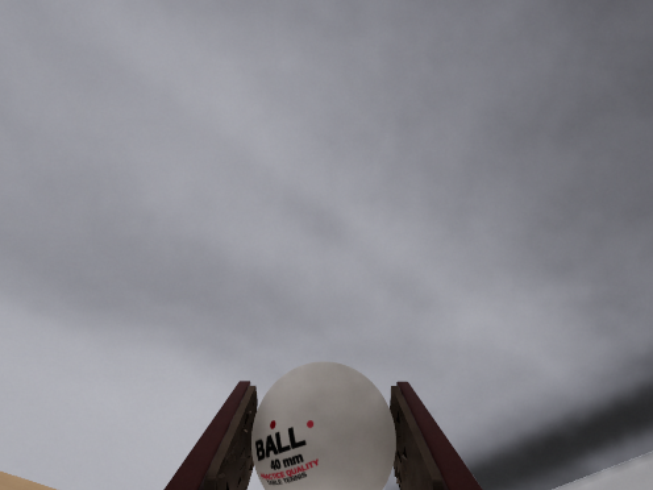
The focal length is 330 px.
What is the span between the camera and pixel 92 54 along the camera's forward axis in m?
0.117

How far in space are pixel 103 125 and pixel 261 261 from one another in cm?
7.8

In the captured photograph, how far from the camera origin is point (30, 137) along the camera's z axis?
0.128m

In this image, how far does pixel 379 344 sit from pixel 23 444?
0.248 metres

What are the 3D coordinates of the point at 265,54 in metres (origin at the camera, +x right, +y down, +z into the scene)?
(-0.021, -0.064, 0.118)

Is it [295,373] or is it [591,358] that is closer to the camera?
[295,373]

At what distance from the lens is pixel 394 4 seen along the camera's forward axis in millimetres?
112

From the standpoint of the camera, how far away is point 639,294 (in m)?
0.160

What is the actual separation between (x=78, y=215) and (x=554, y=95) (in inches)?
7.58

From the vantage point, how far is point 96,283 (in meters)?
0.156

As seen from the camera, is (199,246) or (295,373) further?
(199,246)

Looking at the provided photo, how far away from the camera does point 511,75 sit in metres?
0.121

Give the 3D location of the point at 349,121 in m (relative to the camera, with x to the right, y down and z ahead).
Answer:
(0.009, -0.045, 0.127)

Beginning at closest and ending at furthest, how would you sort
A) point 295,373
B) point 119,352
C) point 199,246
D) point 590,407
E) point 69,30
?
point 295,373
point 69,30
point 199,246
point 119,352
point 590,407

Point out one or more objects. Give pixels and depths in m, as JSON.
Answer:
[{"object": "white ping pong ball", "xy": [320, 435], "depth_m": 0.072}]

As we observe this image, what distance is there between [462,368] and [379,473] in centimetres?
12.5

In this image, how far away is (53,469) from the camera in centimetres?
22.1

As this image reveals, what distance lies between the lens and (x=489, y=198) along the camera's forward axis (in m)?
0.140
